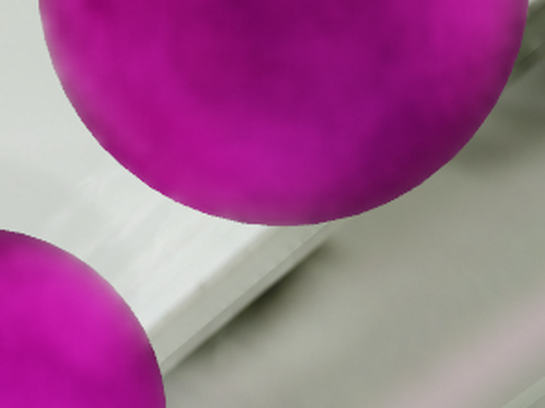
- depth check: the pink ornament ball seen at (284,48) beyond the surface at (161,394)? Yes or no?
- No.
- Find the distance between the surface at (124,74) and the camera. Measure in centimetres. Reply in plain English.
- The surface at (124,74) is at a depth of 12.9 centimeters.
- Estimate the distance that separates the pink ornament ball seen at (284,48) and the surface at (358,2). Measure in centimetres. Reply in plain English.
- Measured point to point, the pink ornament ball seen at (284,48) and the surface at (358,2) are 0.8 centimeters apart.
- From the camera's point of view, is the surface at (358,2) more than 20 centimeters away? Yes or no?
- No.
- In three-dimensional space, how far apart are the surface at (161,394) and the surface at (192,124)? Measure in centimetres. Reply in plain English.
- Straight-line distance, the surface at (161,394) to the surface at (192,124): 6.3 centimeters.
